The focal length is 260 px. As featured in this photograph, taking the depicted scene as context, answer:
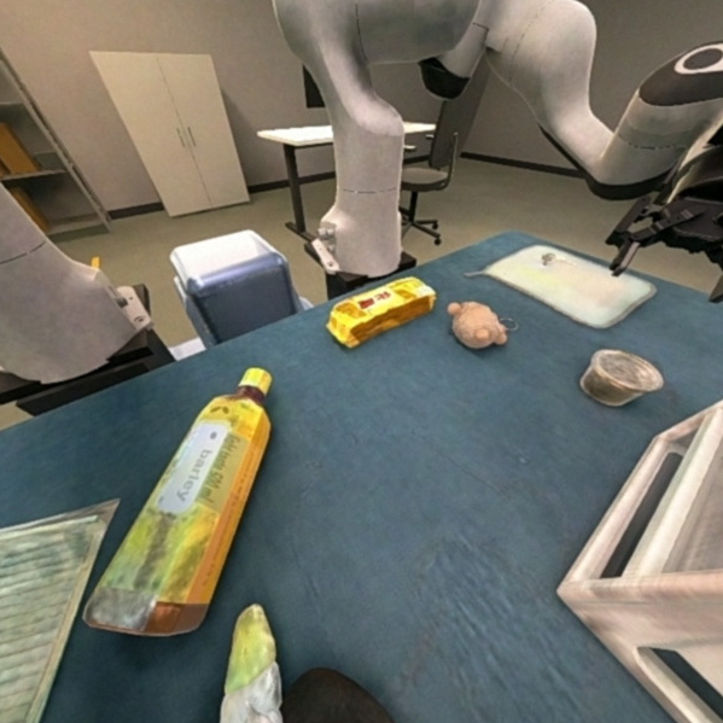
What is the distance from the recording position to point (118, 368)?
35.0 cm

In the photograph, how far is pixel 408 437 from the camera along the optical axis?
0.286 m

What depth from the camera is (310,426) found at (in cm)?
29.3

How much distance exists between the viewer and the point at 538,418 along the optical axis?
306 millimetres

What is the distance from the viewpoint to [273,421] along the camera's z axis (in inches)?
11.64

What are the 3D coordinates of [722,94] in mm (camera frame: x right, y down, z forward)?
(423, -314, 317)

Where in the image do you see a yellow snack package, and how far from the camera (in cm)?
(372, 319), 36.9 cm

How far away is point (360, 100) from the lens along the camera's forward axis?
0.346m

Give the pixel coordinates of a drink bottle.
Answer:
(202, 511)

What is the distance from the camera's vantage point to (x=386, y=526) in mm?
228

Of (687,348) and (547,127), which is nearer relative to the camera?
(687,348)

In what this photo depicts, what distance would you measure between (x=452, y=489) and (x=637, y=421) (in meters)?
0.239

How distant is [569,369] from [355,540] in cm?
34.5

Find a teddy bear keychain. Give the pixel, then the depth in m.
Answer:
(480, 328), 0.347 m

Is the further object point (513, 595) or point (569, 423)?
point (569, 423)

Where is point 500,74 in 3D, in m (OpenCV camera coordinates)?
(0.266, -0.556, 0.506)

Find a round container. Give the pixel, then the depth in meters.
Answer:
(592, 384), 0.318 meters

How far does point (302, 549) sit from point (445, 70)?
816mm

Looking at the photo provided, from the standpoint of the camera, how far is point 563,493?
0.251m

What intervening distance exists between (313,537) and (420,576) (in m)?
0.091
